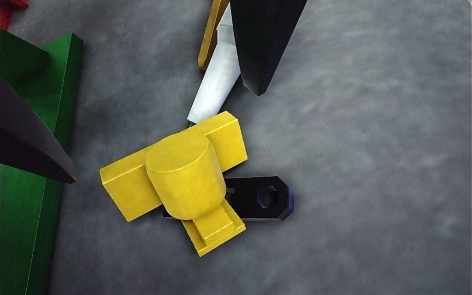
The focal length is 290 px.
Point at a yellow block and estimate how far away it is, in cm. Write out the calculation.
Location: (146, 186)
Opposite edges: (163, 138), (216, 247)
Span in the image = √((216 - 163)² + (247 - 138)²) = 121 px
Physical span ≈ 4.1 cm
Depth = focal length · physical span / span in the image = 290 · 4.1 / 121 = 9.8 cm
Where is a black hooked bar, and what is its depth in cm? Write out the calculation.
Location: (254, 194)
Opposite edges: (234, 198), (293, 198)
Span in the image = 293 - 234 = 59 px
Physical span ≈ 2.2 cm
Depth = focal length · physical span / span in the image = 290 · 2.2 / 59 = 10.8 cm
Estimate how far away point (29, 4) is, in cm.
25.5
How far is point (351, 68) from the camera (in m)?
0.121
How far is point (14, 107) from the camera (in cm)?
6.9
